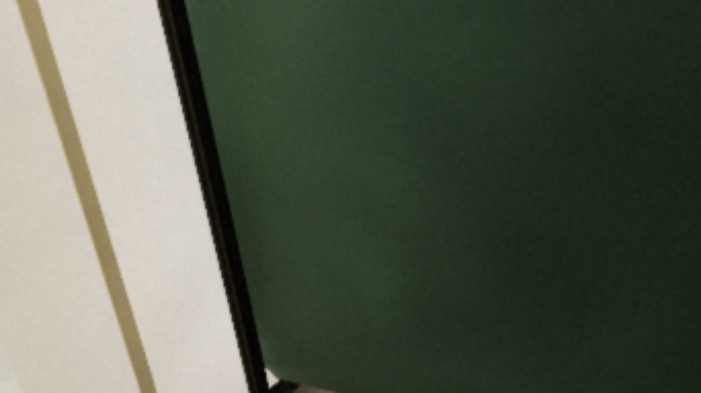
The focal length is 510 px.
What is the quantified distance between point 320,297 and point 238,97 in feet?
0.867

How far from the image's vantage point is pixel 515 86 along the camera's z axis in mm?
462

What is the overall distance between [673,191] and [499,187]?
0.166 metres

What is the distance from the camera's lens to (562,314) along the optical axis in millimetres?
493

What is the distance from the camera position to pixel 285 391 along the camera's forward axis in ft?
2.628

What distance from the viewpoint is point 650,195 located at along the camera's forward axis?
0.411 m

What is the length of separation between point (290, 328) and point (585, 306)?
406 millimetres

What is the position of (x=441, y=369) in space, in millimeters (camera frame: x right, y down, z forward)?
(118, 216, 610)

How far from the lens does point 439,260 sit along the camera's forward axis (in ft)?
1.857

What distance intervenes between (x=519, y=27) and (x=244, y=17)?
314 millimetres

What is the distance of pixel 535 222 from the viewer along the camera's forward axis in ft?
1.590

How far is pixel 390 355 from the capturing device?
65.1 centimetres

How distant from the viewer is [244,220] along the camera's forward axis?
0.703m

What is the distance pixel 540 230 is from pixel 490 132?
111mm

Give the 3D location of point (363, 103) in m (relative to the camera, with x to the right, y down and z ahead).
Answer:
(0.023, -0.098, 0.568)

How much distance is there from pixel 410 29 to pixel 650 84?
0.235 metres

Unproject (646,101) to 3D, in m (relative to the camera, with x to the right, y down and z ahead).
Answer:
(0.256, -0.083, 0.395)

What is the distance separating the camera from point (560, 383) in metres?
0.517
